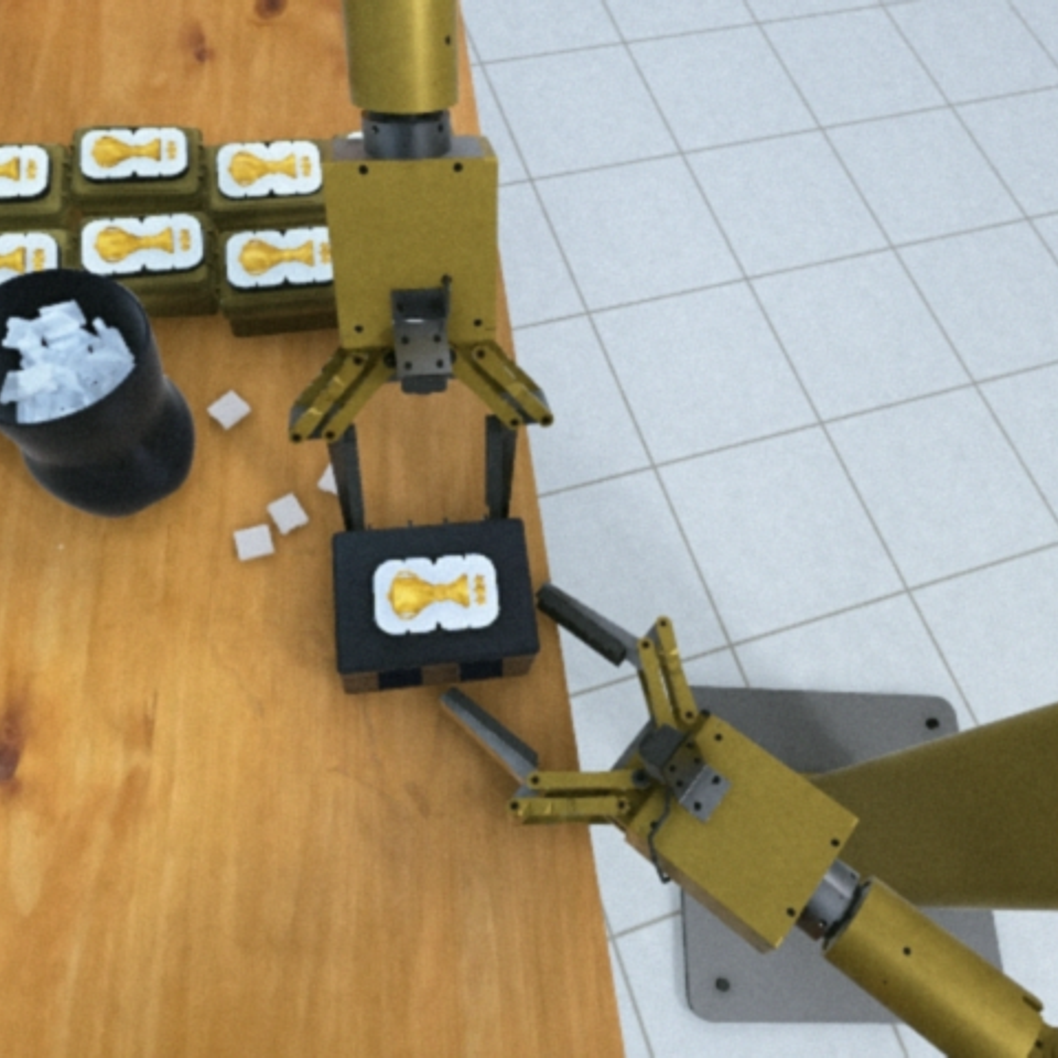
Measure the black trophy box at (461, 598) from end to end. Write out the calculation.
Physical span ≈ 11.9 cm
Edges: (335, 612), (533, 591)
Apparent span = sqrt((533 - 335)^2 + (612 - 591)^2) = 199 px
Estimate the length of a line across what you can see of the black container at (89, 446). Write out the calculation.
Physical span ≈ 9.5 cm
Edges: (20, 445), (151, 329)
Apparent span = sqrt((151 - 20)^2 + (445 - 329)^2) = 175 px
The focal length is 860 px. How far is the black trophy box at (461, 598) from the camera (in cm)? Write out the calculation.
Distance from the camera = focal length * physical span / apparent span = 860 * 11.9 / 199 = 51.4 cm
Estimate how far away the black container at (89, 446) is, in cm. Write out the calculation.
Distance from the camera = focal length * physical span / apparent span = 860 * 9.5 / 175 = 46.7 cm
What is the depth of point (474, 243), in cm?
42.8
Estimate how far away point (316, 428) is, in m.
0.49
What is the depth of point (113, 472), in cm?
52.8
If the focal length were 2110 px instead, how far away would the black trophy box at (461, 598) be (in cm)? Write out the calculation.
Distance from the camera = focal length * physical span / apparent span = 2110 * 11.9 / 199 = 126.2 cm
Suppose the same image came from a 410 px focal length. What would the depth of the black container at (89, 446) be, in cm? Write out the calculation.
Distance from the camera = focal length * physical span / apparent span = 410 * 9.5 / 175 = 22.3 cm
